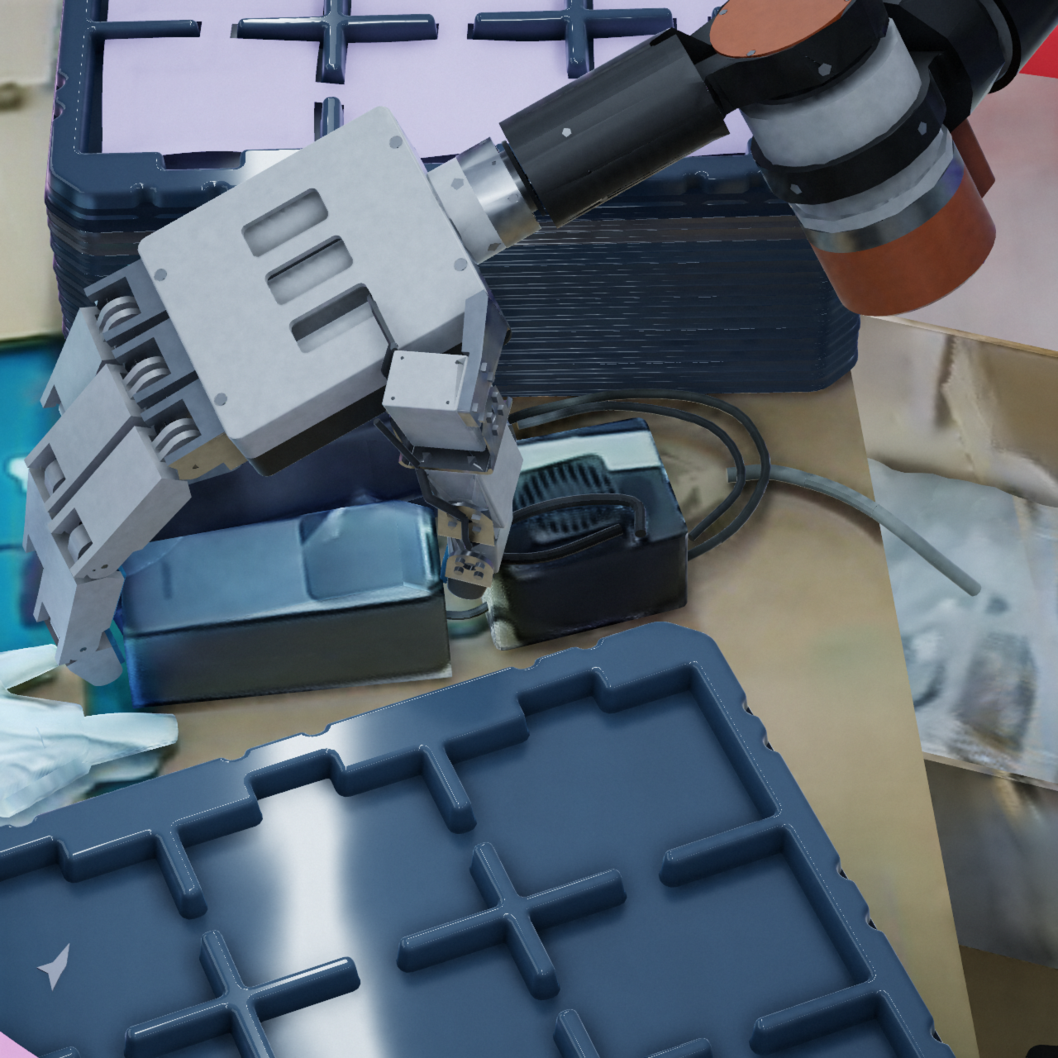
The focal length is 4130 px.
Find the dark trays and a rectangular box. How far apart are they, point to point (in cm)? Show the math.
Dark trays: pixel (637, 238), depth ≈ 174.8 cm
Rectangular box: pixel (386, 612), depth ≈ 167.3 cm
Gap across the image ≈ 18.8 cm
Depth gap = 174.8 - 167.3 = 7.5 cm
Total distance = √(gap across the image² + depth gap²) = √(18.8² + 7.5²) = 20.2 cm
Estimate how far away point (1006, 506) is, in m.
2.254
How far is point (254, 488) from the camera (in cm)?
173.1
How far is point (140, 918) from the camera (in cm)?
151.1
